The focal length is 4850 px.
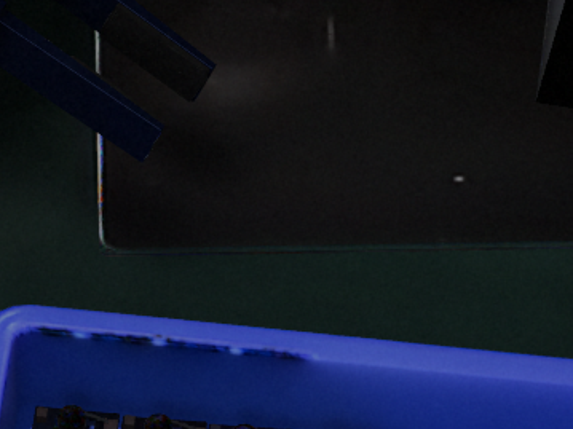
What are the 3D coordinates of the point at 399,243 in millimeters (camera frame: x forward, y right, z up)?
(2227, 52, -13)

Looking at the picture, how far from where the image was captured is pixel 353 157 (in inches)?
88.84

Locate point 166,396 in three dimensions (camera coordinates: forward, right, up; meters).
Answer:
(2.148, -0.053, -0.081)

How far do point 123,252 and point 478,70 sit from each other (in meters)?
0.198

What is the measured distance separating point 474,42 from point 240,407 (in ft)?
0.823

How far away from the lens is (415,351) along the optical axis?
83.39 inches

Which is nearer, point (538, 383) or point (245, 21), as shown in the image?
point (538, 383)

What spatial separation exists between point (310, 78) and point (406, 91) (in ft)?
0.149

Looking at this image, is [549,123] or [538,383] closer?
[538,383]

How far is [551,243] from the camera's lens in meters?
2.229

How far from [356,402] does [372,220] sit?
0.126m

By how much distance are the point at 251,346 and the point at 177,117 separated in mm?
187

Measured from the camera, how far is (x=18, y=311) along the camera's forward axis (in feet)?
6.974

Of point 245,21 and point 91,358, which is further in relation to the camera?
point 245,21

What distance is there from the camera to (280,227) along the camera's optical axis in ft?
7.318

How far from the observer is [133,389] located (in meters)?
2.147

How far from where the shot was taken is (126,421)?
2.154 metres

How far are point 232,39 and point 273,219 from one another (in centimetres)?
10.9

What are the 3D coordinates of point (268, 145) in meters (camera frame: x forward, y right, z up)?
(2.259, -0.008, 0.032)

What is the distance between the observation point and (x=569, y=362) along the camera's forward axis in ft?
6.944

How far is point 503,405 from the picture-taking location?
6.979 feet
